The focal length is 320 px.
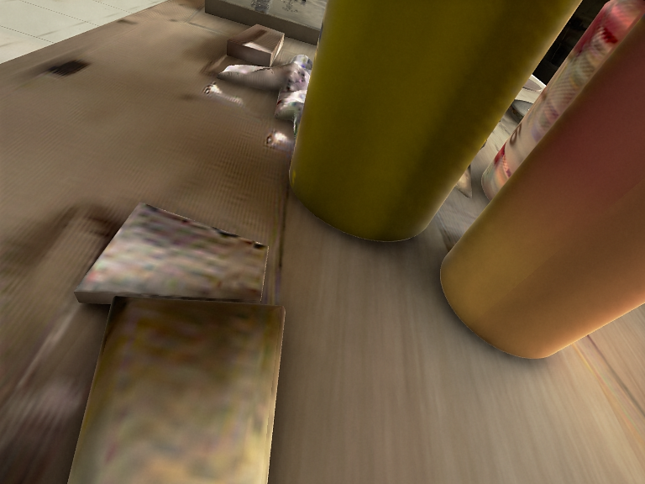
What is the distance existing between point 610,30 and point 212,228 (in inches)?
8.77

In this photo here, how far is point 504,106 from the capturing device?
0.422 ft

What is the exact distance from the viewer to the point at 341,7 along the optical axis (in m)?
0.118

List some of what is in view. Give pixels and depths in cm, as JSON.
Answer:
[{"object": "brown rectangular block", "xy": [260, 40], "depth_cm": 31.2}]

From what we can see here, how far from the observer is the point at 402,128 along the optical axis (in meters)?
0.125

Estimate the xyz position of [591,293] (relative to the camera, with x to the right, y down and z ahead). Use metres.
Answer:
(0.092, 0.018, 0.108)

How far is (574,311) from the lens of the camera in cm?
11.5

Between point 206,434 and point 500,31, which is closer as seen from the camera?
point 206,434

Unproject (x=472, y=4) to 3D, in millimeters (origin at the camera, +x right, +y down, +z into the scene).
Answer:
(45, -72, 96)

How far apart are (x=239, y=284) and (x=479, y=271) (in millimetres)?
100

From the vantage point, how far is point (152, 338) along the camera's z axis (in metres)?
0.088

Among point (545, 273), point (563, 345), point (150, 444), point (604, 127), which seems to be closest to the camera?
point (150, 444)

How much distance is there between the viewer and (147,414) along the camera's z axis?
2.98 inches

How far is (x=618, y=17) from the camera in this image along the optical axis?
160 millimetres

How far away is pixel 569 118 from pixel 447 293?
3.33 inches

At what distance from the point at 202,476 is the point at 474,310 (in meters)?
0.119

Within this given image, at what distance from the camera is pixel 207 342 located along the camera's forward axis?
91mm

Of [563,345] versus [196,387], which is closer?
[196,387]
